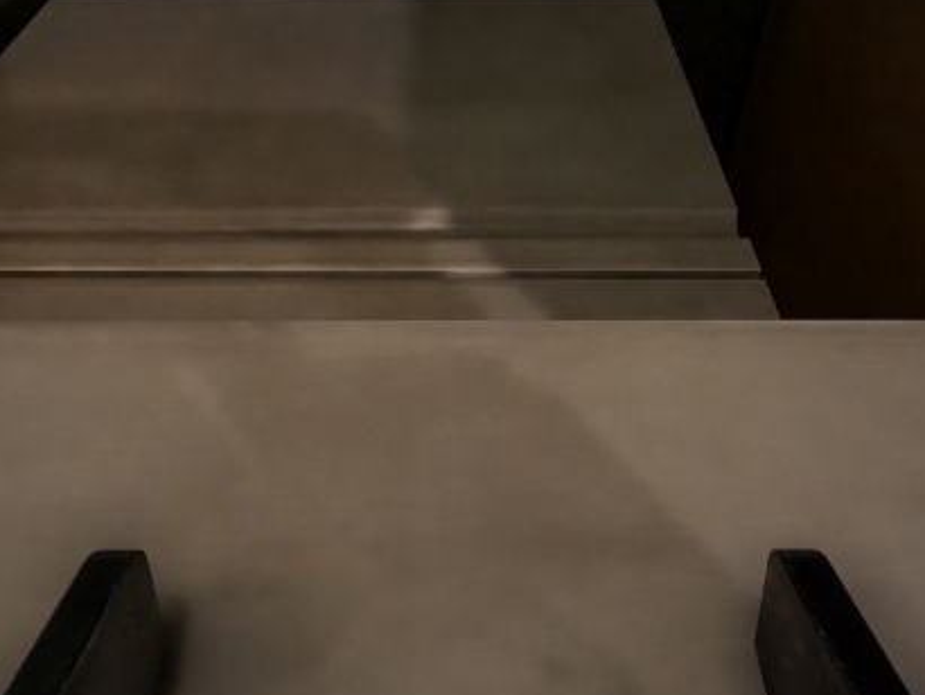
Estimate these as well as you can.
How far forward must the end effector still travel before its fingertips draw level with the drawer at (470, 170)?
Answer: 11.8 in.
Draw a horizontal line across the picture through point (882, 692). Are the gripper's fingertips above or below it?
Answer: Above.
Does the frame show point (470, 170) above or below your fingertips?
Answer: Above.
